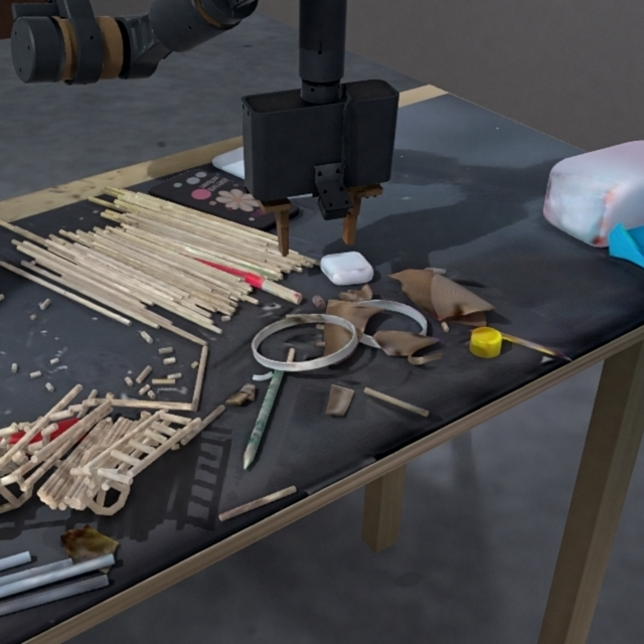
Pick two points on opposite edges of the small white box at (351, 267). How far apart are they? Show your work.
True span ≈ 4.9 cm
Edge pixels: (323, 271), (371, 265)
Span in the image = √((371 - 323)² + (271 - 265)²) = 48 px
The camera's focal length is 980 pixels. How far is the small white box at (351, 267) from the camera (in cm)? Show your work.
Distance from the camera = focal length × true span / span in the image = 980 × 4.9 / 48 = 100.0 cm
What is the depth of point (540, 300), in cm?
97.5
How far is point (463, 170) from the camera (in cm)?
123.3
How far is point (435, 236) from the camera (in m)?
1.086
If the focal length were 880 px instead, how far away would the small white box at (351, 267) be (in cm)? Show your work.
Distance from the camera = focal length × true span / span in the image = 880 × 4.9 / 48 = 89.8 cm
